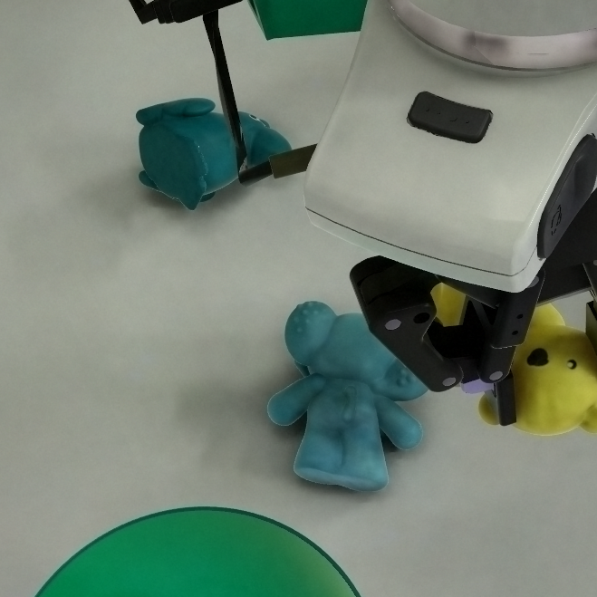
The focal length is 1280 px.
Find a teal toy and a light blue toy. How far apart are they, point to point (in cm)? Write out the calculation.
Teal toy: pixel (188, 147), depth: about 64.4 cm
Light blue toy: pixel (336, 436), depth: about 58.5 cm
Gap in the image plane: about 16.0 cm
Depth gap = 64.4 - 58.5 = 5.9 cm
Total distance = sqrt(gap in the image plane^2 + depth gap^2) = sqrt(16.0^2 + 5.9^2) = 17.1 cm
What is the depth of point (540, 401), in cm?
49.9
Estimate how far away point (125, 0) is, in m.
0.778
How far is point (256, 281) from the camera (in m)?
0.662
